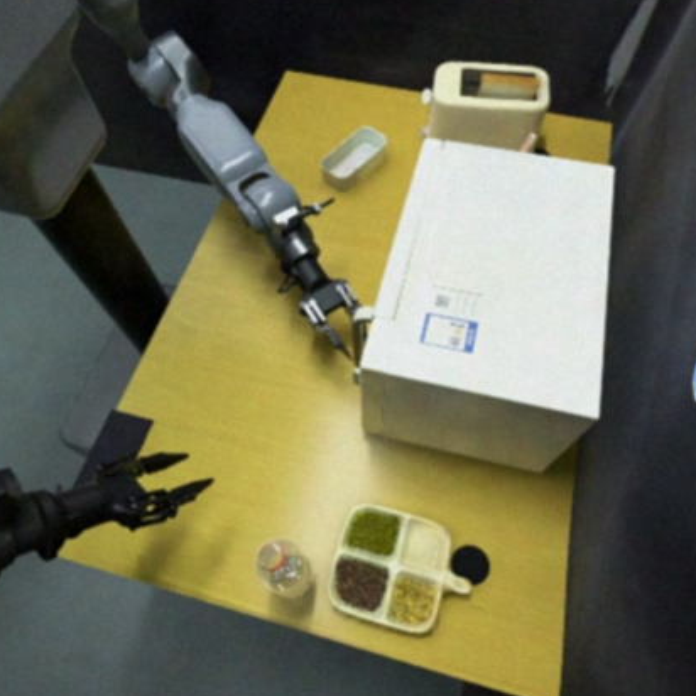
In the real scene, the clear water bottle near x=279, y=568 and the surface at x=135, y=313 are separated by 71cm, point to point.
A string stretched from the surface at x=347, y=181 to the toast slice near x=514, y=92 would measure 36cm.
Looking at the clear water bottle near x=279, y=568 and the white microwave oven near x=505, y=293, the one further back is the white microwave oven.
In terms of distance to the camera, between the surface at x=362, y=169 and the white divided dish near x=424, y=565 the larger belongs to the surface at x=362, y=169.
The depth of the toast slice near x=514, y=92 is 103cm.
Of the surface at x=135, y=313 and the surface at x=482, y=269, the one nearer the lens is the surface at x=482, y=269.
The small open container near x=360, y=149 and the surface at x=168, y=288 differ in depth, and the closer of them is the small open container near x=360, y=149.
